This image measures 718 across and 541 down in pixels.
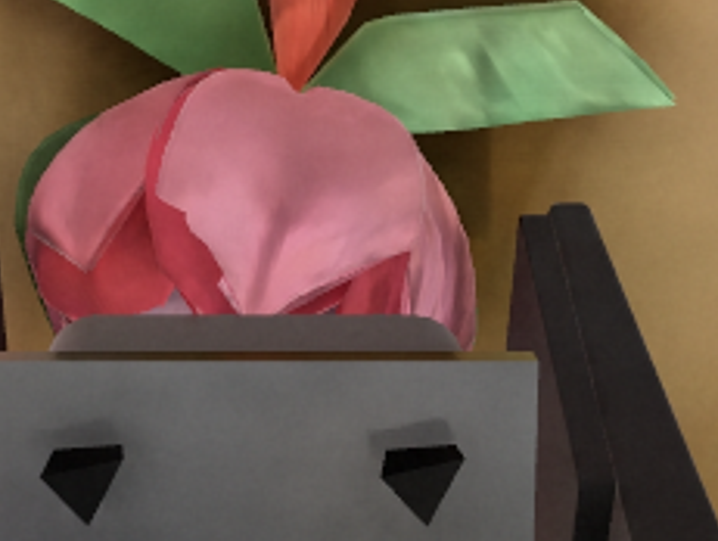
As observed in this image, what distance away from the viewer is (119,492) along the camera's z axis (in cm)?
8.5

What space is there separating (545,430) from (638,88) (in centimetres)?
3.8

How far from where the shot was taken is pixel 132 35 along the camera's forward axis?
179 millimetres

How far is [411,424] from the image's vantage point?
0.085 meters

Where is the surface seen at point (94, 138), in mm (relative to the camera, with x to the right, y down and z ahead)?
(-26, -13, 171)

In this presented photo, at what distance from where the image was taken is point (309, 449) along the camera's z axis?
0.085 metres

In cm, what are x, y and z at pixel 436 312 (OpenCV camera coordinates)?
(0.7, 0.4, 17.2)

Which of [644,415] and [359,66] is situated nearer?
[644,415]

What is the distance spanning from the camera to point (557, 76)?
0.182 metres

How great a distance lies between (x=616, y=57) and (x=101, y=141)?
0.053 meters

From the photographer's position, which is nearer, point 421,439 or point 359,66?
point 421,439

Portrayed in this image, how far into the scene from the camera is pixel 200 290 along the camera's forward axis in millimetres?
161

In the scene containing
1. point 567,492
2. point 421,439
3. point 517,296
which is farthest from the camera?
point 517,296

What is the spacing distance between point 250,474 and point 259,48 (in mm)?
109

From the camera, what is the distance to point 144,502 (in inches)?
3.36

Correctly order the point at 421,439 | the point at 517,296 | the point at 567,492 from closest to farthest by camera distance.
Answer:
1. the point at 421,439
2. the point at 567,492
3. the point at 517,296

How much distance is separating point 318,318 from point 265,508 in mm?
17

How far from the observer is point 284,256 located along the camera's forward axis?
160 millimetres

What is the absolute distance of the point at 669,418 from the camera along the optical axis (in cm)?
15.3

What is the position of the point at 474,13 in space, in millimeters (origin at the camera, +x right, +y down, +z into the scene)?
(12, -27, 186)

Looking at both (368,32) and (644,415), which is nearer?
(644,415)

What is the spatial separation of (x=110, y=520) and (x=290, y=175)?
3.09 inches
